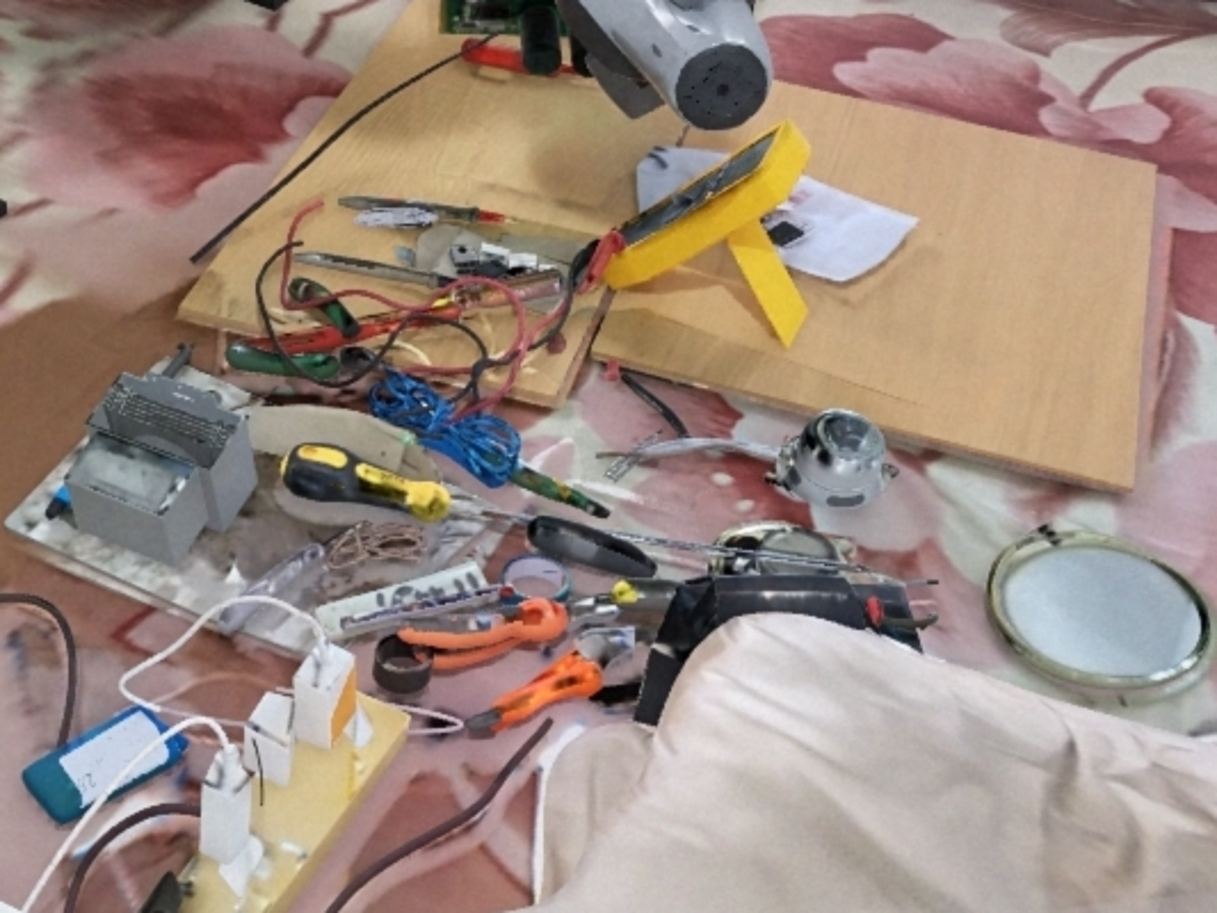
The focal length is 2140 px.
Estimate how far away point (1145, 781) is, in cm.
131.1
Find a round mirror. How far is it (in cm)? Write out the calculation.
Position in the image: (1069, 596)
Endpoints: (988, 575), (1207, 648)
Size in pixels = √((1207 - 988)² + (648 - 575)²) = 231 px
Real size ≈ 16.1 cm
Distance = focal length × real size / size in pixels = 2140 × 16.1 / 231 = 149.2 cm
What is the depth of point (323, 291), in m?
1.70
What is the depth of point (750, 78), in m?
1.53
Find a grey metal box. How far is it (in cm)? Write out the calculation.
Position in the image: (126, 464)
Endpoints: (132, 551), (196, 388)
Size in pixels = √((196 - 132)² + (551 - 388)²) = 175 px
Real size ≈ 12.2 cm
Distance = focal length × real size / size in pixels = 2140 × 12.2 / 175 = 149.2 cm
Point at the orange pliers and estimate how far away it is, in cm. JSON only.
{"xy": [473, 635], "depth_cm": 141.1}
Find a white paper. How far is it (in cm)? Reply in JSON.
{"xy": [871, 231], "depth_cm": 191.2}
